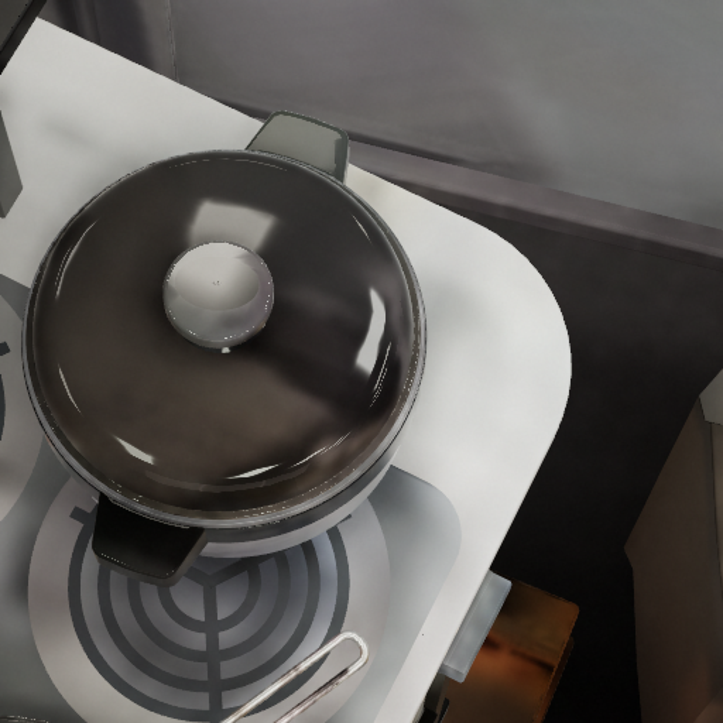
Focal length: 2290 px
I need to know: is the toy grey pot near (144, 535) over 200 centimetres from the camera? -> no
How far is the dark cookware near (291, 309) away from the spot at (514, 521)? Round it. Write numbers in words. -> ninety-eight centimetres
Who's farther from the camera here, the dark cookware near (291, 309) or the spot at (507, 81)? -> the spot at (507, 81)
Range to the spot at (253, 68)? Round it. Write numbers in words. -> one hundred forty-eight centimetres
Please tell me the depth of the spot at (178, 225) as seen from the camera. Round it. Write numbers in words. -> seventy centimetres
checking depth order, the spot at (588, 140) or the spot at (703, 302) nearer the camera? -> the spot at (588, 140)
Would you say the spot at (504, 675) is behind the spot at (514, 521), depth-wise, from the camera's view? -> no
